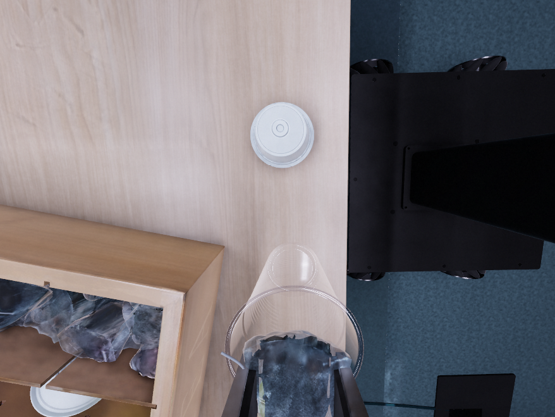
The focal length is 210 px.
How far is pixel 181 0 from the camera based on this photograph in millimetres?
165

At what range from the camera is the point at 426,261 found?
0.60m

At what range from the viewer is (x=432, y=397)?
99.4cm

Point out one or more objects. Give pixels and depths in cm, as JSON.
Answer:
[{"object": "white coffee capsule", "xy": [276, 130], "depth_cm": 14.5}, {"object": "tea bag", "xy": [284, 376], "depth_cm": 9.2}]

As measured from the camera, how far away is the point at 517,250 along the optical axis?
0.58m

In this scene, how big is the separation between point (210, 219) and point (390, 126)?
1.807ft

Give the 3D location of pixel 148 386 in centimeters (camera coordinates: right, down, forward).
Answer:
(-8.5, 11.7, 15.5)

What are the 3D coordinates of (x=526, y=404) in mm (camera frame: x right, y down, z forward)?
(1160, 896, 969)

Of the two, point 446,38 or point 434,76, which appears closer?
point 434,76

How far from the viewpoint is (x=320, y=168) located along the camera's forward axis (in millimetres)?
183

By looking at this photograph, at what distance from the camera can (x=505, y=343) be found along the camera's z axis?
3.015 ft

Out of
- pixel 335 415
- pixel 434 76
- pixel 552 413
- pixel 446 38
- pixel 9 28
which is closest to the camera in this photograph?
pixel 335 415

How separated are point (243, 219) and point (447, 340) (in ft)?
4.00

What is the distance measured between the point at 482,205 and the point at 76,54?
55.0 cm

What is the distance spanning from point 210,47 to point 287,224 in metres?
0.16

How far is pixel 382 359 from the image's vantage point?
0.97 m

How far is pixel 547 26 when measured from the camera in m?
0.67

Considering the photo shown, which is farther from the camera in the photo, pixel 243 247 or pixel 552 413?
pixel 552 413
